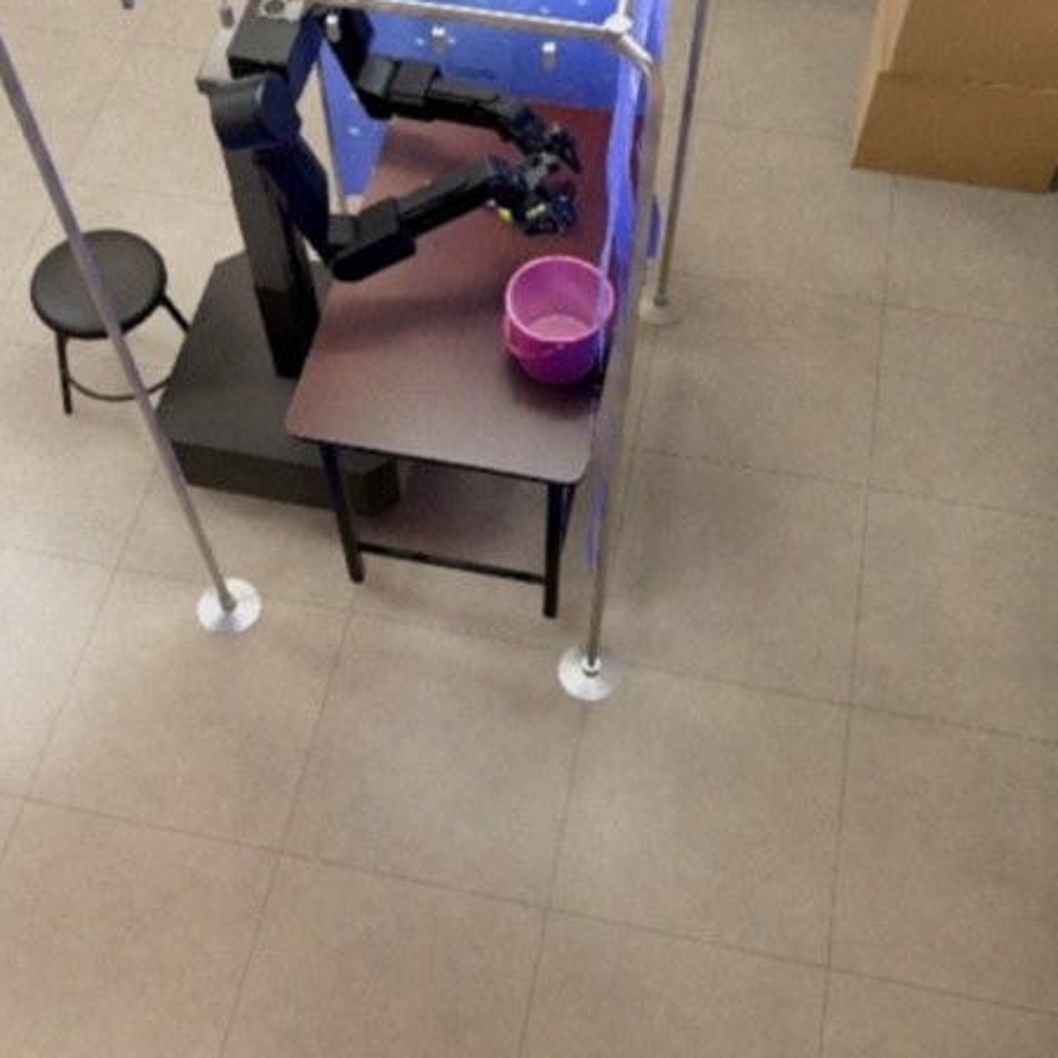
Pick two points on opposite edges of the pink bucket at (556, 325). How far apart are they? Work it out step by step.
Actual span ≈ 24.7 cm
Edge pixels: (551, 256), (551, 383)
Span in the image = 383 - 256 = 127 px
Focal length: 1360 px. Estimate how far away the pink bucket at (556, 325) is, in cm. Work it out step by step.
Distance from the camera = focal length · actual span / span in the image = 1360 · 24.7 / 127 = 264.5 cm
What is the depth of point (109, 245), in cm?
330.2
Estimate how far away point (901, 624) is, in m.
3.264
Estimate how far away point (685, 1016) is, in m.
2.819
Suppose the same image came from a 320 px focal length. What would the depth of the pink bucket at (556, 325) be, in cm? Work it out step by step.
Distance from the camera = focal length · actual span / span in the image = 320 · 24.7 / 127 = 62.2 cm
